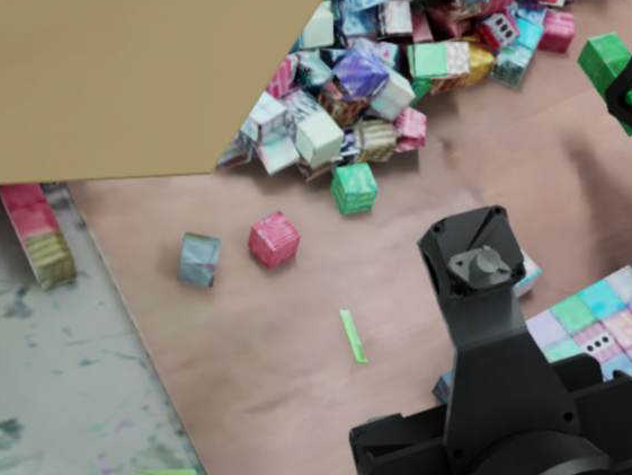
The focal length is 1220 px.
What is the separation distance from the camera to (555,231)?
733 millimetres

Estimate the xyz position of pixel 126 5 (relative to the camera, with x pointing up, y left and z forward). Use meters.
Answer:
(0.100, 0.081, 0.523)

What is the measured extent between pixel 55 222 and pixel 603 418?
347mm

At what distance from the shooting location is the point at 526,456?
0.37 metres

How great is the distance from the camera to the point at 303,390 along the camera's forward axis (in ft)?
2.11

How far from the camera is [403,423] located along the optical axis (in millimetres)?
422

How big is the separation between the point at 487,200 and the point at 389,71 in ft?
0.32

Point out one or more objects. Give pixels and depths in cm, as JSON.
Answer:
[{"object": "pink cube", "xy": [264, 238], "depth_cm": 66.9}, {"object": "green paper strip", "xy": [178, 474], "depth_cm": 60.7}, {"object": "teal cube", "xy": [194, 267], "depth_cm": 65.4}]

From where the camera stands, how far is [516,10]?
31.08 inches

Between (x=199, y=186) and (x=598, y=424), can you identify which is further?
(x=199, y=186)

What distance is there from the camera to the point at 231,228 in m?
0.69

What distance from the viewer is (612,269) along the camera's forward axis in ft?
2.38

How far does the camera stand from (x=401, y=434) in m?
0.42

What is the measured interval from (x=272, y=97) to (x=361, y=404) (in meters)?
0.18

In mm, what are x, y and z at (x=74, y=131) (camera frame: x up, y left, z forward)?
(40, 91, 462)

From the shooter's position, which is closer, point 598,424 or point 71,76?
point 598,424

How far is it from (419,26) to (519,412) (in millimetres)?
401

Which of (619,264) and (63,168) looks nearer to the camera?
(63,168)
